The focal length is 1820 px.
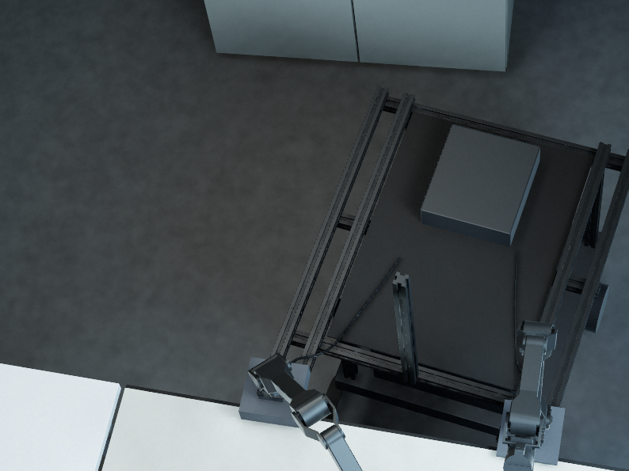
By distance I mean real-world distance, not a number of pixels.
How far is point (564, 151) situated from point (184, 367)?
1.31m

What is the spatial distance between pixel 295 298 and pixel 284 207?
1.01 m

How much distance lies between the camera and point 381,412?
16.057 feet

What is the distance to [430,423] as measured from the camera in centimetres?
486.7

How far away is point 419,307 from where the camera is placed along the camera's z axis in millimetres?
4434

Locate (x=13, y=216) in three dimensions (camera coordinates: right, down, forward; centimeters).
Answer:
(-91.2, -5.7, 549.8)

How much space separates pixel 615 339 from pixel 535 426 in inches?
58.95

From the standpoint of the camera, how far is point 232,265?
5.36 m

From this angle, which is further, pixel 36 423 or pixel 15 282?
pixel 15 282

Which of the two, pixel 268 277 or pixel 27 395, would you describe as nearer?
pixel 27 395

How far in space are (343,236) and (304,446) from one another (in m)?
1.21

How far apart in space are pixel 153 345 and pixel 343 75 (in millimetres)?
1053

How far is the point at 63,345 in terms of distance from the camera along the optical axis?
17.322 ft

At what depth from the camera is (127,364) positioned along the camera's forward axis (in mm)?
5234

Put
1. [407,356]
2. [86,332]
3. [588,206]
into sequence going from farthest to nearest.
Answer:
[86,332]
[588,206]
[407,356]

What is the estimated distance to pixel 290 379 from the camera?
405.0cm

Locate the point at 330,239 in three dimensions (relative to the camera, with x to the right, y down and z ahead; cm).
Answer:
(4.0, 1.0, 453.8)

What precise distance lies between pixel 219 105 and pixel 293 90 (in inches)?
9.23

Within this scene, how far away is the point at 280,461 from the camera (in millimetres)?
4253

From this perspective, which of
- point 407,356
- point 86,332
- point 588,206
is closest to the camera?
point 407,356

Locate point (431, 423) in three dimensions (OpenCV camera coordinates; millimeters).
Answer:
(311, 500, 4868)

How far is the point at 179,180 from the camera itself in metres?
5.51

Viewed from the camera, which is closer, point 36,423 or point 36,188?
point 36,423
